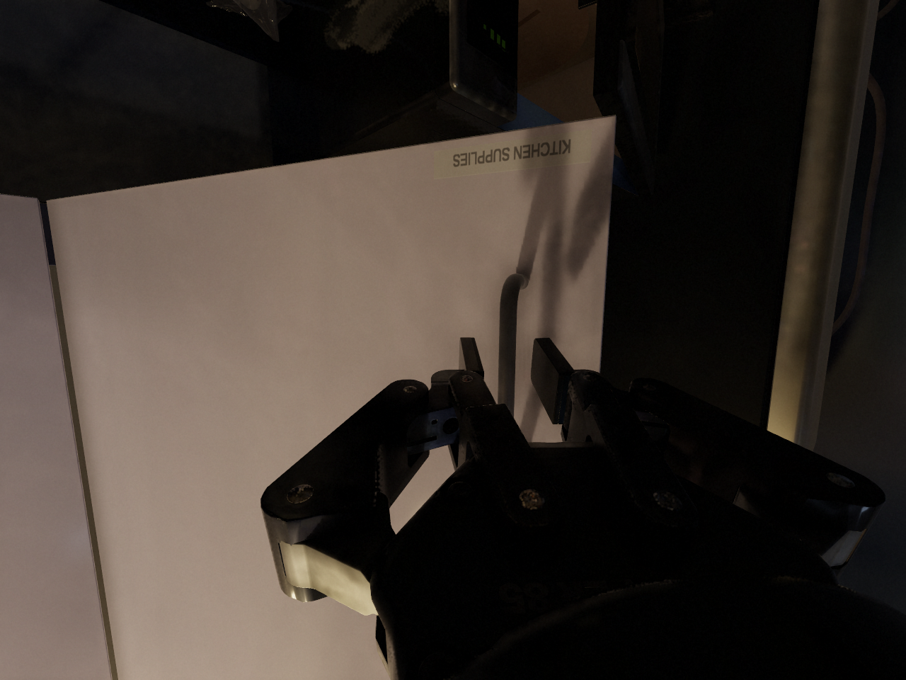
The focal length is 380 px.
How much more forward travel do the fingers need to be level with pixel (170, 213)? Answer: For the fingertips to be even with pixel (170, 213), the arm must advance 149 millimetres.
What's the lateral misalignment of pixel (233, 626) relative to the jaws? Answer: The side-to-side move that centers the gripper on pixel (233, 626) is 208 millimetres left.
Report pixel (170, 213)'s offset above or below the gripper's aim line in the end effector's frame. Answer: Seen from the wrist camera, pixel (170, 213) sits off the gripper axis vertically, at 50 millimetres up.
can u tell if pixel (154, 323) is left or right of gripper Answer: To bring the tool in line with pixel (154, 323), nudge it left.
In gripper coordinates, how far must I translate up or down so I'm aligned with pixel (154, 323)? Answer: The up/down move of the end effector in its own frame that lines it up with pixel (154, 323) is 33 millimetres down.
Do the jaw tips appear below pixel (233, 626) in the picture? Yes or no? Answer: No.
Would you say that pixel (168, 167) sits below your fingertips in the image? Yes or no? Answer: No.
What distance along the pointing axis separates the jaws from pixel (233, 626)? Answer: The approach depth from the fingertips to pixel (233, 626) is about 52 millimetres.
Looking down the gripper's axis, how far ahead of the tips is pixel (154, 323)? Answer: The forward distance from the fingertips along the gripper's pointing direction to pixel (154, 323) is 141 millimetres.
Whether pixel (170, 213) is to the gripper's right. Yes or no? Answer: No.
